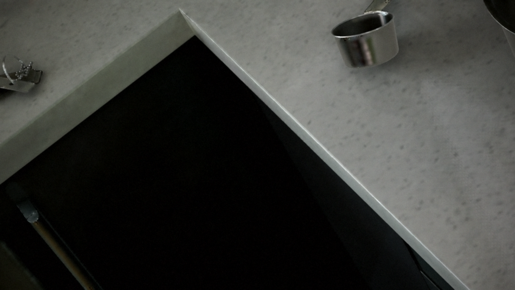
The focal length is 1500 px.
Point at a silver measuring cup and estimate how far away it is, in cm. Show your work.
Pixel: (355, 49)
Endpoints: (338, 49), (394, 24)
Span in the image = √((394 − 338)² + (49 − 24)²) = 61 px
Actual span ≈ 5.0 cm
Depth = focal length × actual span / span in the image = 1500 × 5.0 / 61 = 123.0 cm
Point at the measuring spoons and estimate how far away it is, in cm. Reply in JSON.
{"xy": [25, 79], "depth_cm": 142.9}
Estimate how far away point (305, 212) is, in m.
1.67
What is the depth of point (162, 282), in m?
1.61
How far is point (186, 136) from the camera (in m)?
1.52
